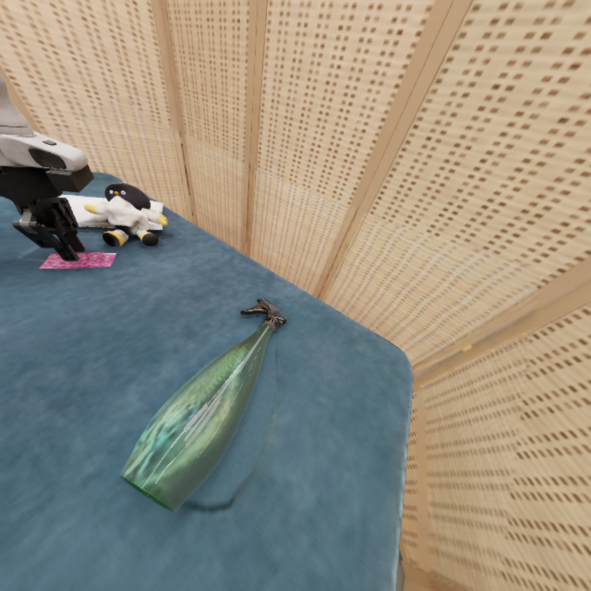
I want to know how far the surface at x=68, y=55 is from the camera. 23.1 inches from the camera.
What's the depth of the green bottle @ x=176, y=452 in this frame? It's 6.0 inches away.
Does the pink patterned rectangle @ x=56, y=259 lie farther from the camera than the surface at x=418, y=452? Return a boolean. False
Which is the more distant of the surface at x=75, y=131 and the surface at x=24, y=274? It's the surface at x=75, y=131.
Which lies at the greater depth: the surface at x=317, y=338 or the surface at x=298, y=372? Probably the surface at x=317, y=338.
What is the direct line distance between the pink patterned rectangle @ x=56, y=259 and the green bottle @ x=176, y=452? About 20.6 inches, straight-line.
